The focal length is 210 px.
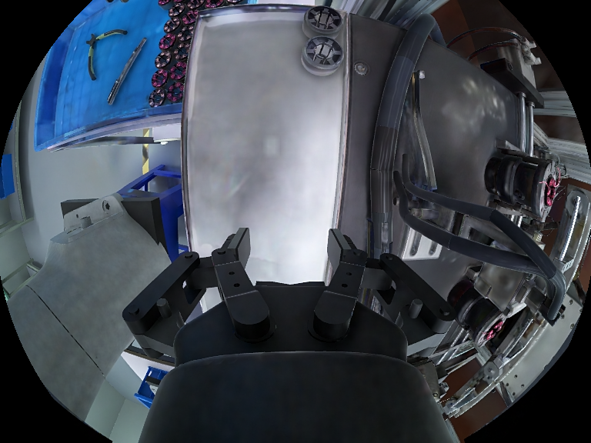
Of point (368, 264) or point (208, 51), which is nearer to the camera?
point (368, 264)

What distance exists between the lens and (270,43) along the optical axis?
0.144 m

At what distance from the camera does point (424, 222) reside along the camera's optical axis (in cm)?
9.1

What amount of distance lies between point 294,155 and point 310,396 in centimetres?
18.2

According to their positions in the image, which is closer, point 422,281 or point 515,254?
point 515,254

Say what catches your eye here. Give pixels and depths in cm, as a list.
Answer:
- grey spoked cylinder (323, 13): 11.8 cm
- grey stator core (319, 68): 14.0 cm
- slender grey rod (136, 51): 20.0 cm
- hoses (527, 248): 4.0 cm

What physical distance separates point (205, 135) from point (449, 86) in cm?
26.1

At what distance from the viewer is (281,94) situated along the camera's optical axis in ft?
0.536

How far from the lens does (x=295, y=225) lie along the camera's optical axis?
20.5 cm

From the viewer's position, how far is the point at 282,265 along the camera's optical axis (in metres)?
0.219

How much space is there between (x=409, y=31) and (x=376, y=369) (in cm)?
23.8

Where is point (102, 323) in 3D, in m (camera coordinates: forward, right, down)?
(0.098, -0.152, 0.080)

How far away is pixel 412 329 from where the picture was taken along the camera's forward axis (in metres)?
0.066

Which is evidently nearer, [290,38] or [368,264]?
[368,264]

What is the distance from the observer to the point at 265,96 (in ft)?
0.535

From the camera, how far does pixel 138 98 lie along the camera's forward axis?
242mm

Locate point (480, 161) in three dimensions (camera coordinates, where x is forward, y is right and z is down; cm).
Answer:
(17.4, 22.6, -7.3)

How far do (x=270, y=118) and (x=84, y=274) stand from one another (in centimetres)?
21.4
